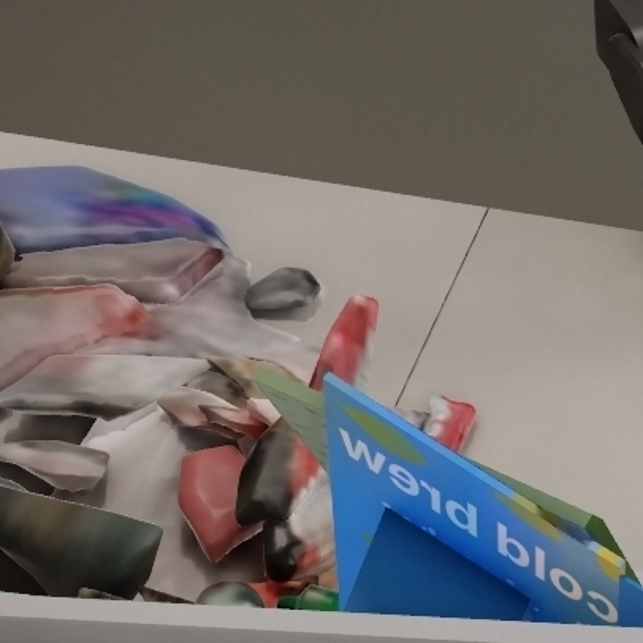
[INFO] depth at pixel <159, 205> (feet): 9.5
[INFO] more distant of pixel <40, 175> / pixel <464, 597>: pixel <40, 175>
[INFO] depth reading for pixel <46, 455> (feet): 8.9
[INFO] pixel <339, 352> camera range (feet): 8.8
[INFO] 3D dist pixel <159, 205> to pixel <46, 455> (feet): 0.8
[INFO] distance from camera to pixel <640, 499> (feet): 8.8
